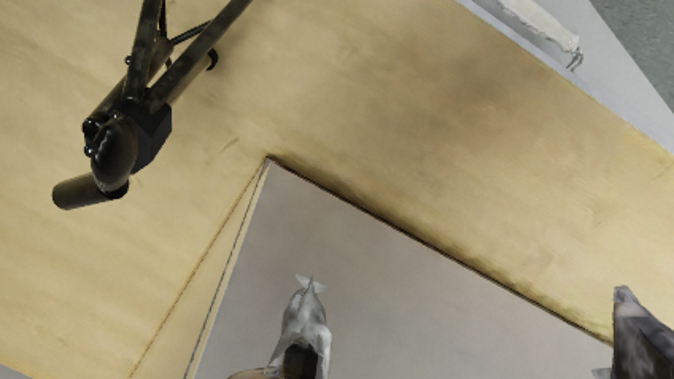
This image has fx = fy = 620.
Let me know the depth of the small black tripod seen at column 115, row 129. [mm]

262

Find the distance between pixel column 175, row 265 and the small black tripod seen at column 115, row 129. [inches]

14.5

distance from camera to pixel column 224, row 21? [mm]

346

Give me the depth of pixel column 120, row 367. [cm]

71.3

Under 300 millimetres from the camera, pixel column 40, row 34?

no

